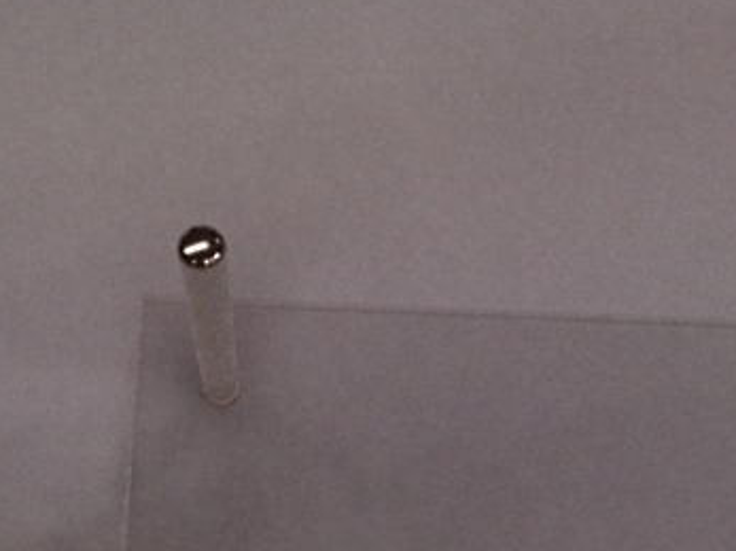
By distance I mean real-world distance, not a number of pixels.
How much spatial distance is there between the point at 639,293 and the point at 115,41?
0.109 meters

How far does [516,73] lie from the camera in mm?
235

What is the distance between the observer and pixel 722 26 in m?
0.242

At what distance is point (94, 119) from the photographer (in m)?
0.224

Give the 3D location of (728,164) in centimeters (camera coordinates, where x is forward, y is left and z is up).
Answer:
(23.2, -6.7, 2.1)

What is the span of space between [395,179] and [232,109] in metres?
0.034

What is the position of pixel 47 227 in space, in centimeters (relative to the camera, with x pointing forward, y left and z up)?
(21.6, 5.9, 0.9)

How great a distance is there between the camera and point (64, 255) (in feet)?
0.705

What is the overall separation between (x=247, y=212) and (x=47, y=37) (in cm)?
5.3

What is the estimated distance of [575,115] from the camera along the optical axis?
0.765 feet

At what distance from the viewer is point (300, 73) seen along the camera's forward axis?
0.231 metres

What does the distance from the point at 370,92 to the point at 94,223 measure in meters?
0.058

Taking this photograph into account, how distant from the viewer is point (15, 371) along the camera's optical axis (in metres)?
0.207

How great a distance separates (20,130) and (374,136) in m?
0.067

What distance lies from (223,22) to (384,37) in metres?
0.031

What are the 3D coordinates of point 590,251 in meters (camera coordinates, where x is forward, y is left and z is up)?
(0.224, -0.040, 0.004)

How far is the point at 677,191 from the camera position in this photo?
0.230 metres

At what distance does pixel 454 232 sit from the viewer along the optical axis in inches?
8.79
